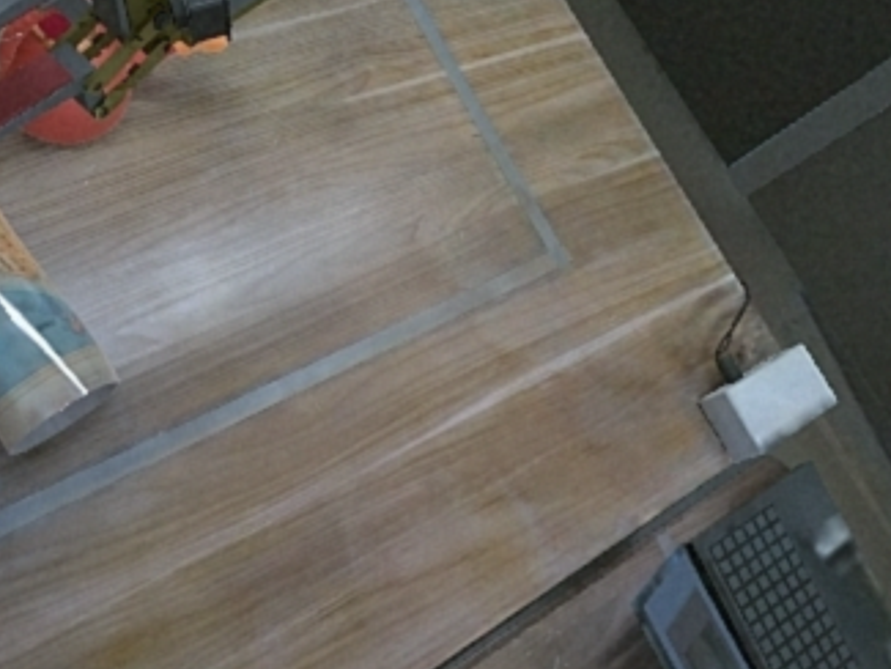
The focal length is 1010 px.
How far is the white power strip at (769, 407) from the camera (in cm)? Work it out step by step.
True size ≈ 7.5 cm
Opposite edges: (748, 371), (787, 435)
Size in pixels = √((787 − 748)² + (435 − 371)²) = 75 px
Distance = focal length × true size ÷ size in pixels = 1010 × 7.5 ÷ 75 = 101.0 cm
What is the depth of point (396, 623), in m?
0.852
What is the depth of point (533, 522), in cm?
94.0
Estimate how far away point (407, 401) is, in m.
0.945
